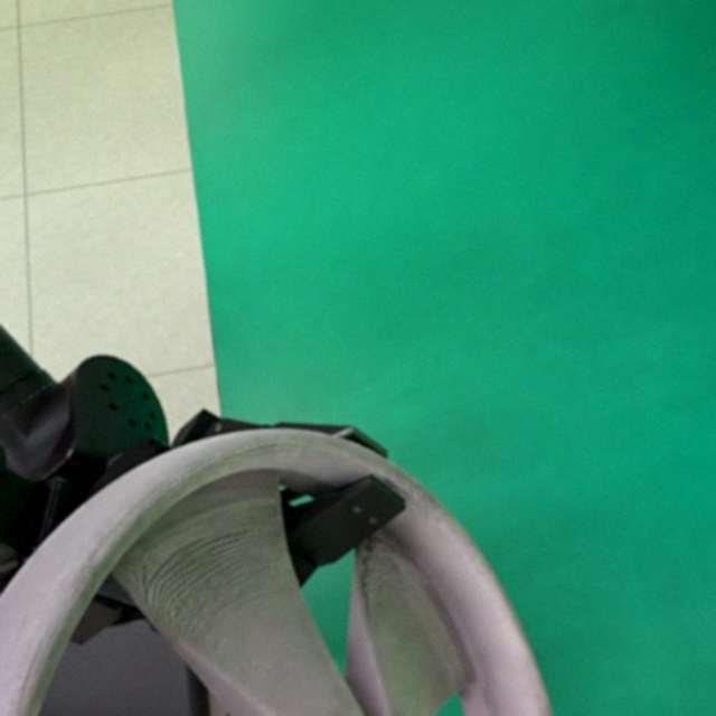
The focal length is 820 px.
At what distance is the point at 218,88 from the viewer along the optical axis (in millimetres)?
805

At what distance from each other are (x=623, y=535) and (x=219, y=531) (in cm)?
43.8

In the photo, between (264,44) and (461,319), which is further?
(264,44)

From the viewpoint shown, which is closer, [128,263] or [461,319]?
[461,319]

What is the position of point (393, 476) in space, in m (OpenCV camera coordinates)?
(0.016, 0.052, 0.362)

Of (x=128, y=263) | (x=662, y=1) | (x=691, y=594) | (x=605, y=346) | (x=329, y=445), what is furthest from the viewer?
(x=128, y=263)

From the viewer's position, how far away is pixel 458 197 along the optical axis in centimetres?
76.2

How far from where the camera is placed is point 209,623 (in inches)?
11.48

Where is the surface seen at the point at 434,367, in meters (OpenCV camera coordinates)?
(0.066, 0.008, 0.706)

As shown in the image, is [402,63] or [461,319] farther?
[402,63]

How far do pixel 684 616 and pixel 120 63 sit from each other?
1659 mm

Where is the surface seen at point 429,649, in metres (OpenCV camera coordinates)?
(0.034, 0.139, 0.389)

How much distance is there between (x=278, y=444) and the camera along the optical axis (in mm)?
312

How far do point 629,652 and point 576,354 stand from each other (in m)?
0.245

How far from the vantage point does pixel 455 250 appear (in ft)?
2.439

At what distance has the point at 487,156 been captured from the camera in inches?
30.56

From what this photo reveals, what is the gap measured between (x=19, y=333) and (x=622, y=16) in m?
1.250

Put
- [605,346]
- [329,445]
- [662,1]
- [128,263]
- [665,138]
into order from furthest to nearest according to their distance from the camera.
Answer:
[128,263] > [662,1] > [665,138] > [605,346] > [329,445]

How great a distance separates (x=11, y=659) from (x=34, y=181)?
5.505ft

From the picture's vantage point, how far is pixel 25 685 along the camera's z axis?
0.691ft

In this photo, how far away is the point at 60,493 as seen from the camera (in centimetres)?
41.7

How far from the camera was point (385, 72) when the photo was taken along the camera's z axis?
81.0 centimetres

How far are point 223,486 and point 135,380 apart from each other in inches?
9.13
